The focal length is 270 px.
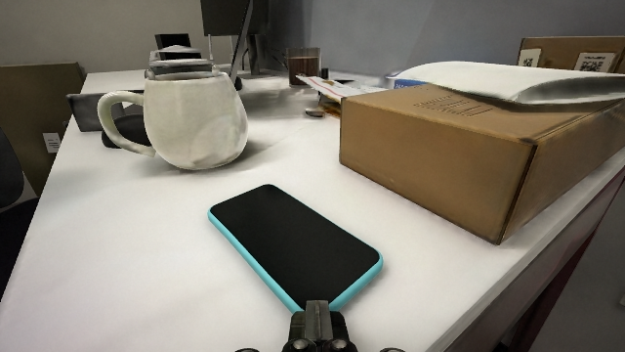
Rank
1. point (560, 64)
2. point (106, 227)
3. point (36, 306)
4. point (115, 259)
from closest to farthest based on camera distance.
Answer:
point (36, 306), point (115, 259), point (106, 227), point (560, 64)

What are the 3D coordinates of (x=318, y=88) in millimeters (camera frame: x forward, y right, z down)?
(542, 13, -176)

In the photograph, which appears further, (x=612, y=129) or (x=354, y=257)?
(x=612, y=129)

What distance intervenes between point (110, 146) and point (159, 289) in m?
0.32

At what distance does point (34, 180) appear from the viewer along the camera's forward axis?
136.9 cm

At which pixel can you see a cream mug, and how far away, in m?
(214, 131), 0.292 m

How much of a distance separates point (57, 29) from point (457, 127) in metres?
1.91

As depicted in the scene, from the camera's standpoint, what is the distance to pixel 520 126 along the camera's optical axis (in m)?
0.19

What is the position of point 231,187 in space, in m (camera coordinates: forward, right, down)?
(0.283, -0.085, 0.012)

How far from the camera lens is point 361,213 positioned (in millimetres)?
236

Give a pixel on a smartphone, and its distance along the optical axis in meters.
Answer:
(285, 226), 0.206 meters

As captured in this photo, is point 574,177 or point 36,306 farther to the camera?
point 574,177

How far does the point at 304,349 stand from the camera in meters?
0.09

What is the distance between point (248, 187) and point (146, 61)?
1722 millimetres

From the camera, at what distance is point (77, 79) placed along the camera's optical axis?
1321 mm

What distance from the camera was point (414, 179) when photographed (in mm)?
239

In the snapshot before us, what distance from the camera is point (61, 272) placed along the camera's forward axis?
183 mm

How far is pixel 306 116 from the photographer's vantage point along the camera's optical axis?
0.53 metres

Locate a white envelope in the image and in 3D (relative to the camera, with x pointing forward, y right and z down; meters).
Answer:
[561, 81], at (0.288, 0.267, -0.101)

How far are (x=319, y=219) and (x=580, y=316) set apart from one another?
2.439 feet
